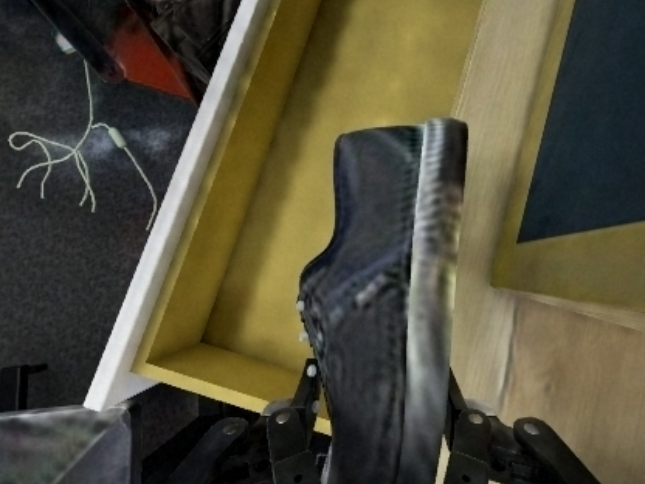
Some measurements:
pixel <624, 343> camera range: 8.1 inches.
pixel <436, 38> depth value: 17.0 inches.
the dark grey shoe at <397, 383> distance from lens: 4.4 inches.
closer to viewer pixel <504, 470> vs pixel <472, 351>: Pixel <504, 470>.
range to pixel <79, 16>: 57.2 inches.
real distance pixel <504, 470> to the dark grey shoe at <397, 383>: 1.9 inches.
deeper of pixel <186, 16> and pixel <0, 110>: Pixel <0, 110>.
